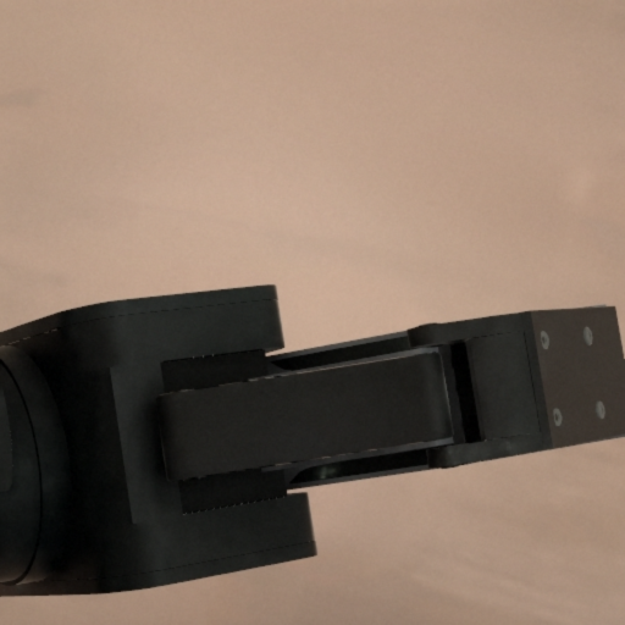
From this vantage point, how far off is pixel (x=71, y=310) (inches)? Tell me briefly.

Relative to the camera, pixel (x=71, y=310) sits at a depth of 13.2 inches.

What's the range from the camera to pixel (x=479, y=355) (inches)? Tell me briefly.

The distance from the camera to pixel (x=479, y=355) is 13.0 inches.

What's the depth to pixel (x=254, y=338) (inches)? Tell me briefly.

The range from the camera to pixel (x=254, y=338) is 13.6 inches.

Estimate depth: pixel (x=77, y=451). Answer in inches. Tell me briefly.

In this image, the depth of pixel (x=77, y=451) is roughly 13.2 inches.

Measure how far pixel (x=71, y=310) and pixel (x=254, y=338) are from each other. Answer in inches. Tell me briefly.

The 3D distance between pixel (x=71, y=310) and pixel (x=254, y=338) comes to 1.4 inches.

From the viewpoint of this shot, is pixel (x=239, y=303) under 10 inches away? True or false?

False

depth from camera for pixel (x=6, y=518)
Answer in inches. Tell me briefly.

Measured from the camera, pixel (x=6, y=518) is 13.2 inches away.

